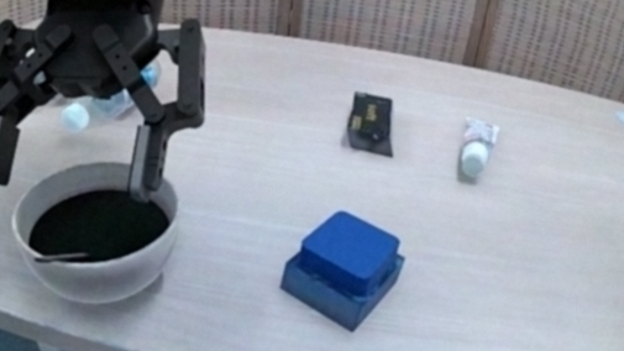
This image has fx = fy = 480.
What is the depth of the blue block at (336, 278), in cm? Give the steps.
Real size ~ 7.6 cm
Edges: (316, 311), (371, 223)
Apparent size = sqrt((371 - 316)**2 + (311 - 223)**2) = 104 px
Distance from the camera = focal length * real size / apparent size = 480 * 7.6 / 104 = 35.1 cm
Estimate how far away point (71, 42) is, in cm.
26.0
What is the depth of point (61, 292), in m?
0.284
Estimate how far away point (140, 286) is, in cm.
30.0
